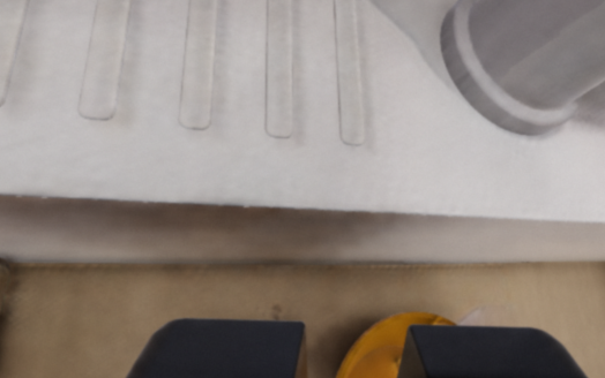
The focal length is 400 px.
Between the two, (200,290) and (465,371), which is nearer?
(465,371)

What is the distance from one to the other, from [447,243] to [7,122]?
0.13m

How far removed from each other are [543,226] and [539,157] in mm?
22

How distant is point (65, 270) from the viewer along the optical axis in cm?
16.3

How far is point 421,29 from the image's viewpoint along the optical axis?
0.12 m

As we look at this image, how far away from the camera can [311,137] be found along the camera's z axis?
0.309 feet

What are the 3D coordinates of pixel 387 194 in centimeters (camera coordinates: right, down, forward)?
(2.1, 0.1, 9.5)

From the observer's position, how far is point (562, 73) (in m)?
0.10

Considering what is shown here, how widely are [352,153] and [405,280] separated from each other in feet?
0.40

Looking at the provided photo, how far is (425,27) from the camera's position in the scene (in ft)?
0.38

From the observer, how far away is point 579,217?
0.11 meters

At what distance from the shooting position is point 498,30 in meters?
0.10

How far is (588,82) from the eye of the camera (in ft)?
0.32

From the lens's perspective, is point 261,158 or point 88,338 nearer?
point 261,158

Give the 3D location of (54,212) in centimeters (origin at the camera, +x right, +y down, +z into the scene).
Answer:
(-5.2, 0.5, 8.6)

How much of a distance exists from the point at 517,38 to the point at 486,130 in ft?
0.08

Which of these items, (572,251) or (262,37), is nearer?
(262,37)

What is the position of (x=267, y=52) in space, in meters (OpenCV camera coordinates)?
(-0.008, -0.033, 0.097)

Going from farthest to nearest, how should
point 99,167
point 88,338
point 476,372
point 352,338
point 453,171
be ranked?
1. point 352,338
2. point 88,338
3. point 453,171
4. point 99,167
5. point 476,372

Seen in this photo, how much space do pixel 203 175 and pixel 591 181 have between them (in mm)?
116

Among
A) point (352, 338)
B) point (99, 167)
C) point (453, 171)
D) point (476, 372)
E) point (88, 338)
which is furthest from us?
point (352, 338)

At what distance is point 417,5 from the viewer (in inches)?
4.64

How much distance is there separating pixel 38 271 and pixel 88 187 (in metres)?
0.11
